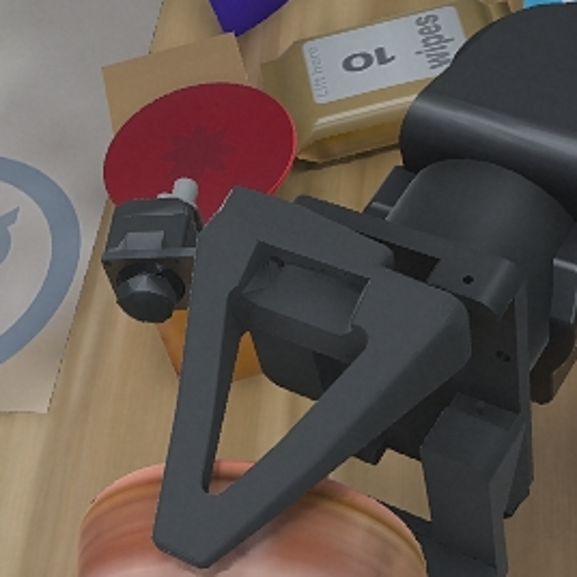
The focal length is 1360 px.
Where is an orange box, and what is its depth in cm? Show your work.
Pixel: (212, 52)
Edge pixels: (107, 101), (241, 62)
Span in pixels = √((241 - 107)² + (101 - 62)²) = 140 px
Actual span ≈ 6.7 cm
Depth = focal length × actual span / span in pixels = 1360 × 6.7 / 140 = 65.1 cm
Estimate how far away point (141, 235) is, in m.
0.40
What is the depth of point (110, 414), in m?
0.66
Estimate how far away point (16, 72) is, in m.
0.80
